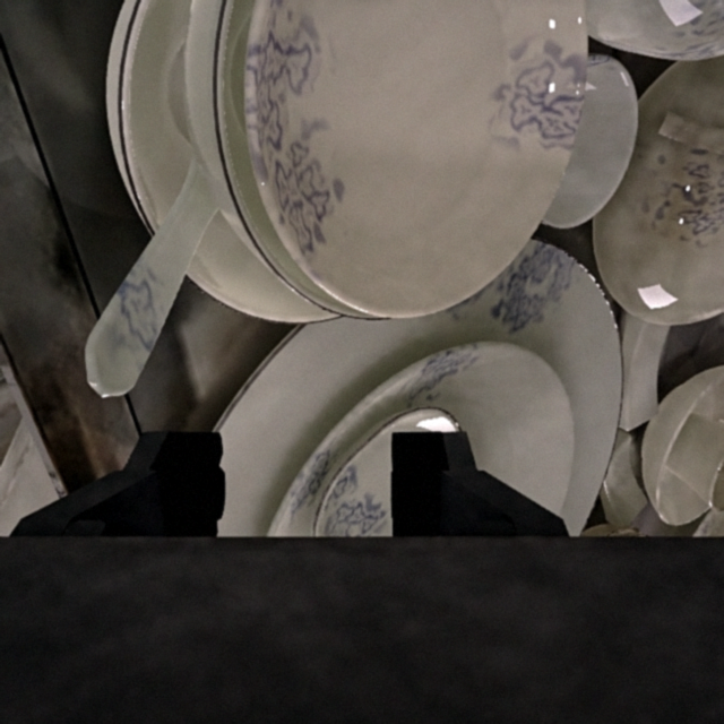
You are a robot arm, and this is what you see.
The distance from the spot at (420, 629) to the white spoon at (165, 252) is 12.4 cm.
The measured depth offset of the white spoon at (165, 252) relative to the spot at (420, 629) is 9.7 cm.
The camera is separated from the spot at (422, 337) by 33.4 cm.
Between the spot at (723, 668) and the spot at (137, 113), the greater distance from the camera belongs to the spot at (137, 113).
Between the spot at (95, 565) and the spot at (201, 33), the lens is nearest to the spot at (95, 565).
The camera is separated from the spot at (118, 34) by 18.5 cm.
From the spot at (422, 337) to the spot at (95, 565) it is 24.3 cm.
